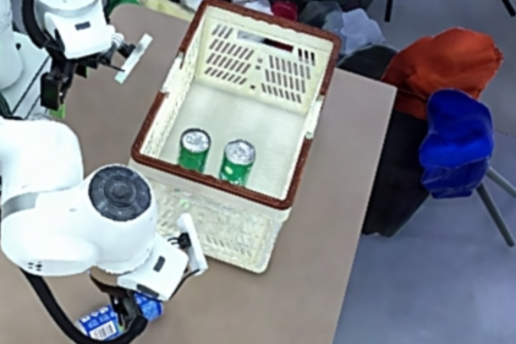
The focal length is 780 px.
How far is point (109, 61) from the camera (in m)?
1.06
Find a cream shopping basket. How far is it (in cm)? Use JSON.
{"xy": [198, 102], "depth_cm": 150.2}
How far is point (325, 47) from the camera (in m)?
1.36
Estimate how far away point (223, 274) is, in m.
1.29
